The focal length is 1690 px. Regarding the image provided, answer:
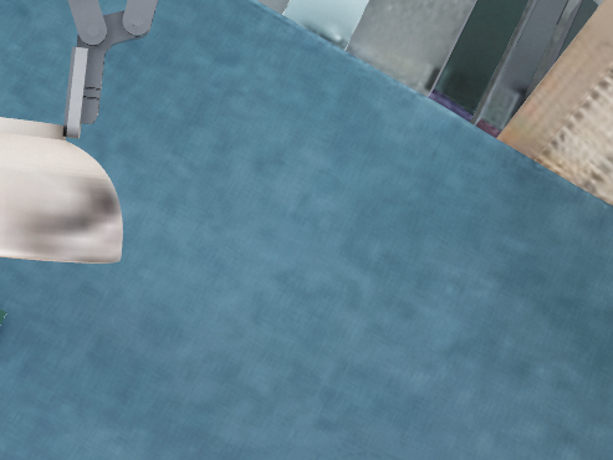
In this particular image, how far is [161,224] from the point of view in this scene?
102.6 centimetres

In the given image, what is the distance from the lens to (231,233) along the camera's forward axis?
1039 millimetres

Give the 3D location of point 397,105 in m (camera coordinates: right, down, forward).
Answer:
(0.059, -0.082, 1.124)

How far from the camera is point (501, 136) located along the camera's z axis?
3.897 ft

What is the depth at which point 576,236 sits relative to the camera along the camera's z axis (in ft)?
3.67

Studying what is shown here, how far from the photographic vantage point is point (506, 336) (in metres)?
1.06

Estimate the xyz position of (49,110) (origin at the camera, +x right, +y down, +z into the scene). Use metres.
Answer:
(-0.158, -0.074, 1.040)

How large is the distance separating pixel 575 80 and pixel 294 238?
21.7 cm

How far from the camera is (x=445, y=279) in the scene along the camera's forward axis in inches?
42.16

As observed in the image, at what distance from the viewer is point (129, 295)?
3.271 ft

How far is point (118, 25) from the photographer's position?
0.72 metres

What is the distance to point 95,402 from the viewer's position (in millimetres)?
958

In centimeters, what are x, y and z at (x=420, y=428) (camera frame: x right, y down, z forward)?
(6.9, 11.9, 101.5)
